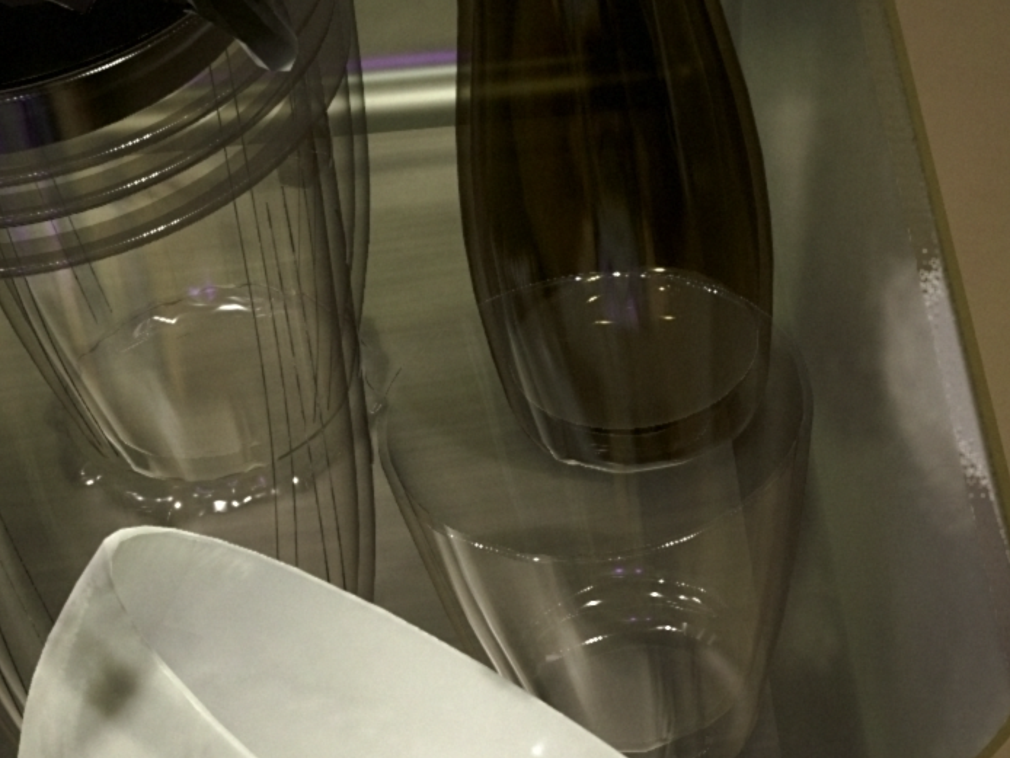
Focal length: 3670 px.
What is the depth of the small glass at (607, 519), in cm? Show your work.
True size: about 7.2 cm
Edge pixels: (387, 478), (795, 555)
Size in pixels = sqrt((795 - 387)^2 + (555 - 478)^2) = 415 px
Depth = focal length * true size / size in pixels = 3670 * 7.2 / 415 = 63.7 cm
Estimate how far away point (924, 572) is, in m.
0.576
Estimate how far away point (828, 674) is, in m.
0.682
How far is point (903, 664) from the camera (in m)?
0.605
